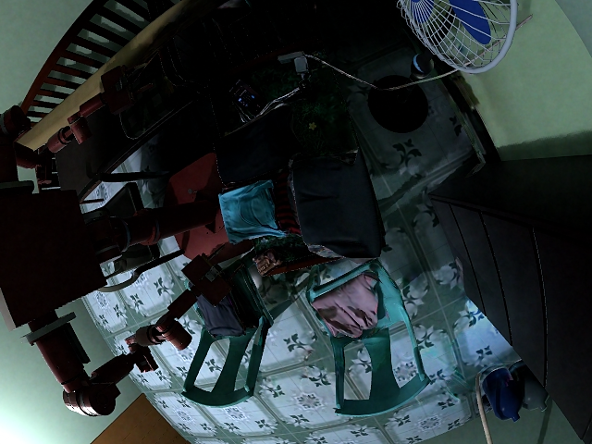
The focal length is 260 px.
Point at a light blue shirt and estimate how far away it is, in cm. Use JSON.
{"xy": [240, 209], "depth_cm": 89.5}
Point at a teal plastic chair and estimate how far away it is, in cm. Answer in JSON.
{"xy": [388, 399], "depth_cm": 72.3}
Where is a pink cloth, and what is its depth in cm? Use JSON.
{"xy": [361, 292], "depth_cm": 100.4}
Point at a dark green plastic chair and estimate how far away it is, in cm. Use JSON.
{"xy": [242, 280], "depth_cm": 112.7}
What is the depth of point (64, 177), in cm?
130.5
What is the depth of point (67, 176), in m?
1.295
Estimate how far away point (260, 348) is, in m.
0.997
